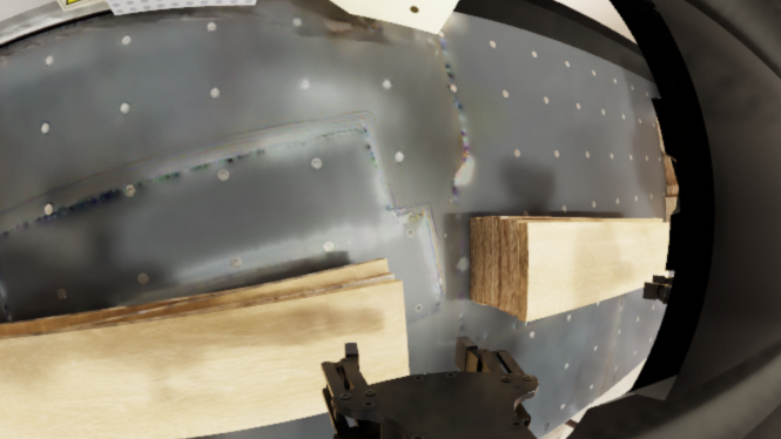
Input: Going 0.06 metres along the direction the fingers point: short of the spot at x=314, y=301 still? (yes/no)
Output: No.
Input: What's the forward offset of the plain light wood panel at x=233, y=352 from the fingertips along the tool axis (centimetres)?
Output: It's 2.4 centimetres.
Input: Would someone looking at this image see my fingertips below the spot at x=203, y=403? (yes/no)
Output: No.
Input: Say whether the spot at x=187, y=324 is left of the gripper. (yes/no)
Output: Yes.
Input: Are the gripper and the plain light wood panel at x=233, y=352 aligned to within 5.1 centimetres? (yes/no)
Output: No.
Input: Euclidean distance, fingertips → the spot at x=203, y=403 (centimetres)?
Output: My estimate: 14.2 centimetres.
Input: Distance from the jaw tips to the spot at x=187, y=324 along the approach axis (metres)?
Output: 0.018 metres forward.
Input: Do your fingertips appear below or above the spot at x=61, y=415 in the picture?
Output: In the picture, the fingertips are above the spot at x=61, y=415.
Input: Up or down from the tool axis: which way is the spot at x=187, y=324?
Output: You'd move up.
